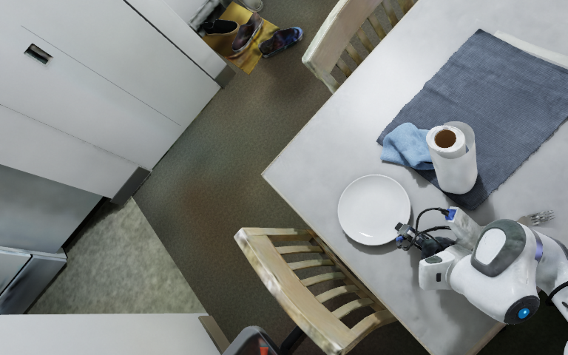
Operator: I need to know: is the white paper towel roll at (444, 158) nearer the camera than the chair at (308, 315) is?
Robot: Yes
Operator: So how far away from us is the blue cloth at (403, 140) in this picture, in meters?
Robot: 1.00 m
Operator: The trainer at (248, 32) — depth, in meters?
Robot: 2.47 m
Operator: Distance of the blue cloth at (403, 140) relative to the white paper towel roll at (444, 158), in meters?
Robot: 0.29 m
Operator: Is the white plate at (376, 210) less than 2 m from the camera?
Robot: Yes
